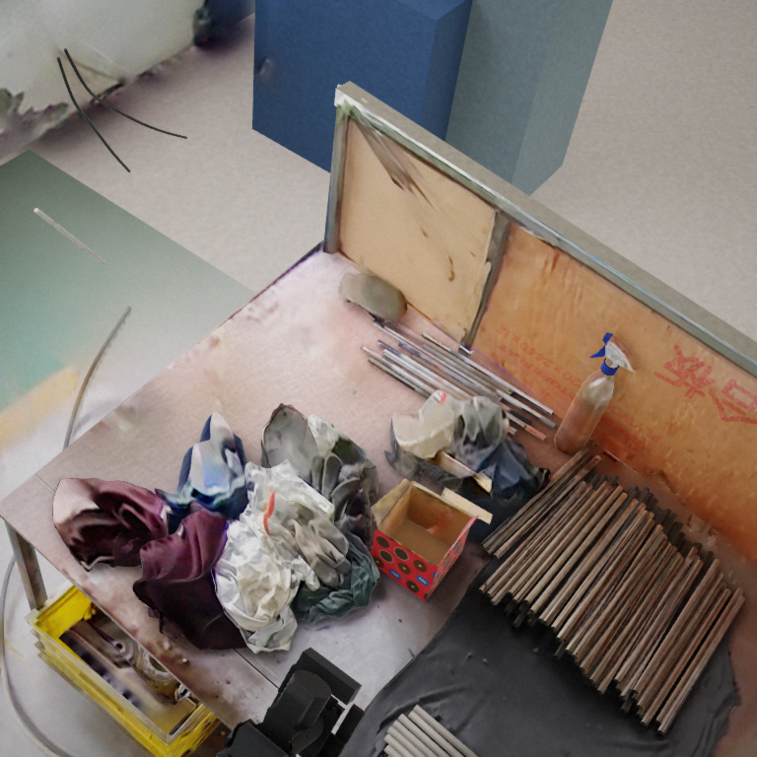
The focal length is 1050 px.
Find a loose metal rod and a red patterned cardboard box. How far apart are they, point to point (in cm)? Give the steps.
Loose metal rod: at (551, 425), depth ≈ 226.2 cm
Red patterned cardboard box: at (405, 529), depth ≈ 206.0 cm
Difference in the image plane ≈ 37.5 cm
Depth difference = 226.2 − 206.0 = 20.2 cm
Distance = √(difference in the image plane² + depth difference²) = √(37.5² + 20.2²) = 42.6 cm
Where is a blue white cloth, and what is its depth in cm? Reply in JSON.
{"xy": [197, 488], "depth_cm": 194.8}
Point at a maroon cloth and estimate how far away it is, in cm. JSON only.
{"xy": [189, 611], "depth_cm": 184.7}
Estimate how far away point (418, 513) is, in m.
2.041
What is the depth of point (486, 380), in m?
2.325
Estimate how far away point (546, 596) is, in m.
1.943
